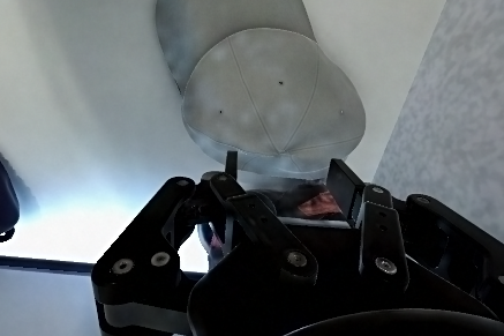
How much farther forward along the approach axis is the grey cap at [211, 15] than the fingertips? I need it in inches. 4.1 inches
Would the gripper have to move left or right to meet the grey cap at [211, 15]? left
If I want the jaws centered on the grey cap at [211, 15] vertically in the wrist view, how far up or down do I go? I need it in inches. up by 4.3 inches
